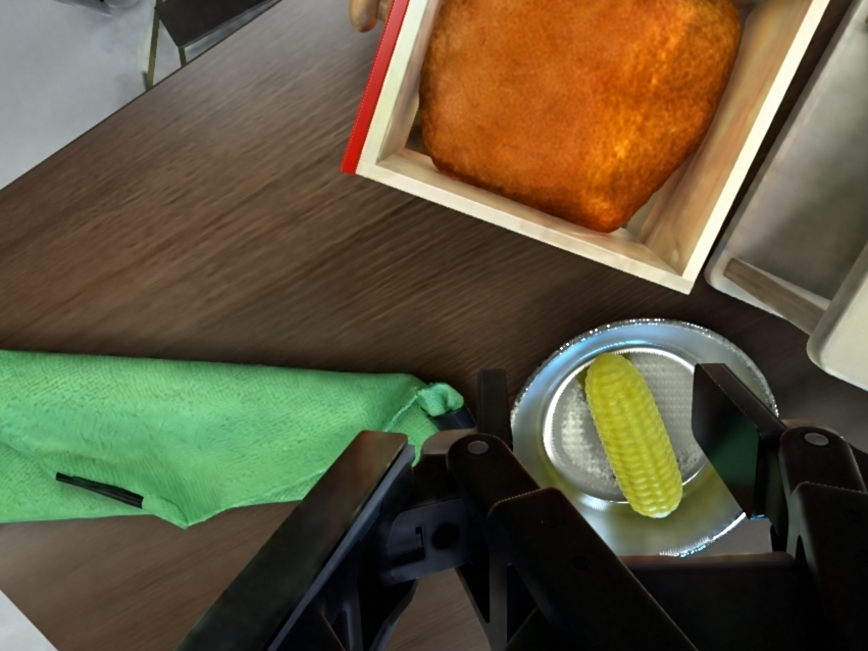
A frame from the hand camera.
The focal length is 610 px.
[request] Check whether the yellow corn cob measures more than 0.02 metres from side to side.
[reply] yes
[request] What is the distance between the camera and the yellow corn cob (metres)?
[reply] 0.292
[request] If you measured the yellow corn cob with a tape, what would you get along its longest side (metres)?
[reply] 0.088
